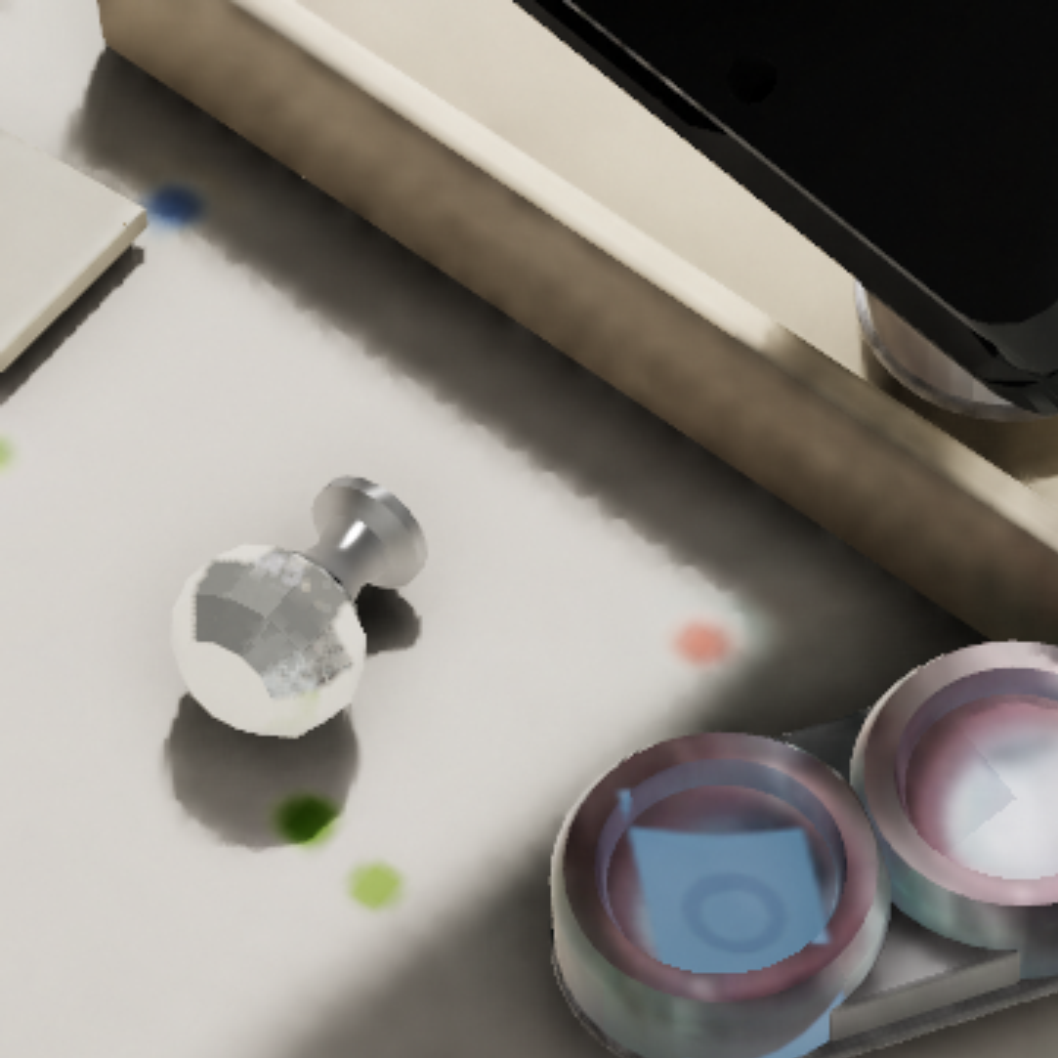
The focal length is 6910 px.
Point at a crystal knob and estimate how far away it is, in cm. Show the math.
Pixel: (265, 634)
Opposite edges: (190, 690), (424, 538)
Size in pixels = sqrt((424 - 190)^2 + (690 - 538)^2) = 279 px
Physical size ≈ 2.7 cm
Distance = focal length * physical size / size in pixels = 6910 * 2.7 / 279 = 66.9 cm
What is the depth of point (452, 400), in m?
0.66
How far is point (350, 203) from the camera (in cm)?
67.1
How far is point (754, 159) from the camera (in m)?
0.55
